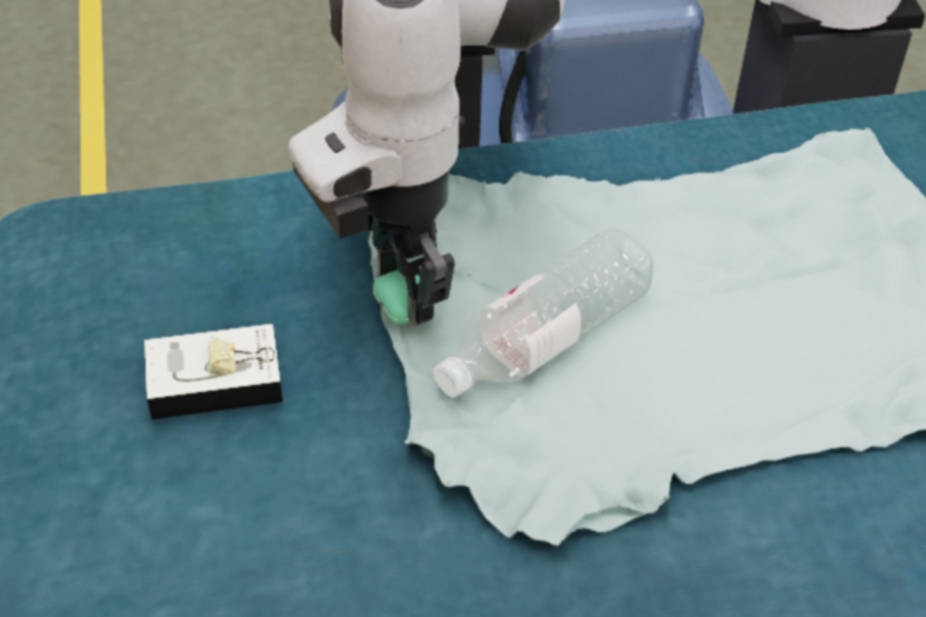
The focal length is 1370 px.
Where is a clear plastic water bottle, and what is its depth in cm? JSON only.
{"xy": [560, 297], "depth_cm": 117.2}
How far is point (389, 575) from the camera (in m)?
1.05
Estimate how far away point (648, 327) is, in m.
1.24
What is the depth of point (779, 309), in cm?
125.7
